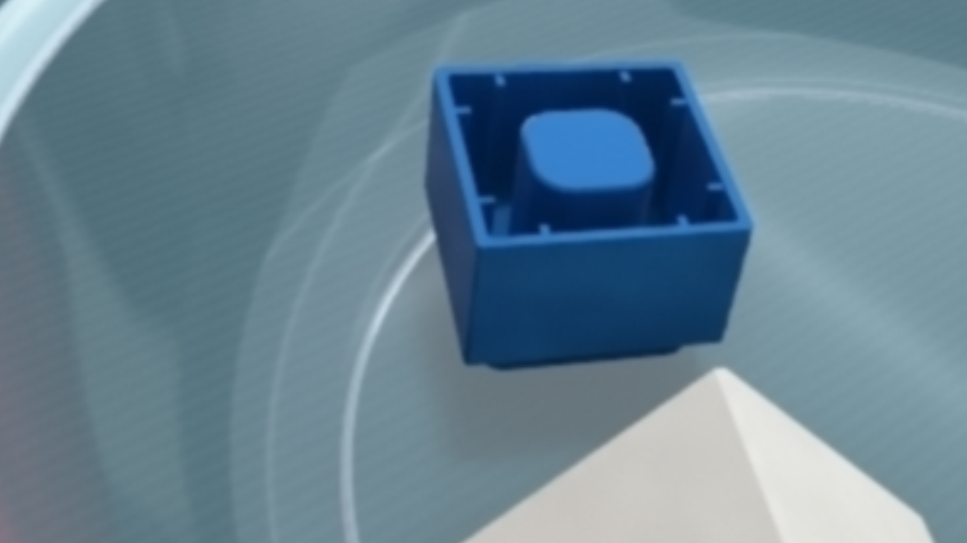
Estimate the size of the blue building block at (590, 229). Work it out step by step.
Actual size ~ 3.8 cm
Edges: (585, 64), (594, 362)
Size in pixels = sqrt((594 - 585)**2 + (362 - 64)**2) = 298 px
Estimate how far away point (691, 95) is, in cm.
18.6
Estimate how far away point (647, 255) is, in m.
0.166
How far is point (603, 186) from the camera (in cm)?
17.0
